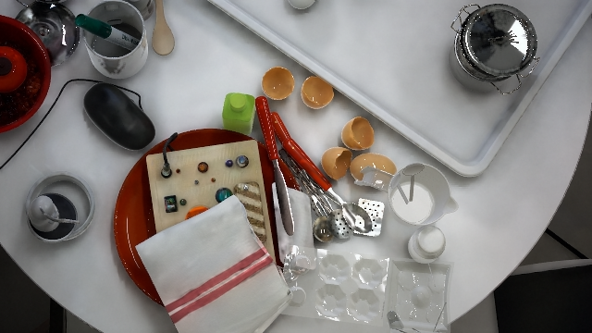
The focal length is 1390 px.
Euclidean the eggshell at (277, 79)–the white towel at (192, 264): 0.30 meters
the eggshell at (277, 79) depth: 1.91 meters
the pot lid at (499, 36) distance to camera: 1.84 meters
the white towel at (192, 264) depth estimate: 1.79 meters
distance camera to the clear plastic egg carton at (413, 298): 1.84 meters
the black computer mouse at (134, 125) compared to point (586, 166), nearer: the black computer mouse at (134, 125)
